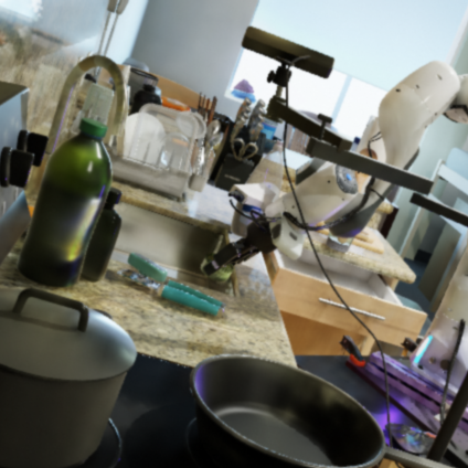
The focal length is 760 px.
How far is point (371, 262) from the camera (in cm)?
241.7
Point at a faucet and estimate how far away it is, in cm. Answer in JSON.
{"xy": [116, 129], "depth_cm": 153.9}
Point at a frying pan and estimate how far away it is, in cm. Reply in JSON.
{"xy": [287, 439], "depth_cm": 105.5}
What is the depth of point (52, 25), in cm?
150.3
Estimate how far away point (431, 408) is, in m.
1.717
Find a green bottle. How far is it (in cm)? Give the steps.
Position in the image: (62, 222)
Edges: (40, 284), (92, 135)
Apparent span = sqrt((92 - 40)^2 + (284 - 135)^2) = 158 px
Real span ≈ 26.4 cm
Depth = focal length * real span / apparent span = 760 * 26.4 / 158 = 127.0 cm
